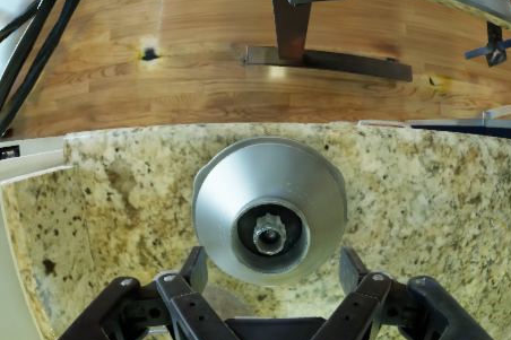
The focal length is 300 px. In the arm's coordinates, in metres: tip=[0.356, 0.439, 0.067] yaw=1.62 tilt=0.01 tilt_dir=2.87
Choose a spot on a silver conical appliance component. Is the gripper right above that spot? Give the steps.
Silver conical appliance component: pixel (288, 197)
Spot straight below the gripper: (273, 232)
Gap right in the picture ≈ 0.011 m
Gap up in the picture ≈ 0.025 m
Picture right, in the arm's axes = (cos(yaw), sin(yaw)) = (cos(1.62), sin(1.62)) = (-0.049, 0.999)
Picture up, in the arm's axes = (-sin(yaw), cos(yaw)) = (-0.999, -0.049)
Move = gap right × picture right + gap up × picture up = 0.011 × (-0.049, 0.999) + 0.025 × (-0.999, -0.049) = (-0.026, 0.010) m
New position = tip + move = (0.356, 0.439) + (-0.026, 0.010) = (0.330, 0.449) m
Length of the move = √((-0.026)² + 0.010²) = 0.028 m
Lined up (within 0.02 m)? 0.028 ≥ 0.02, so no
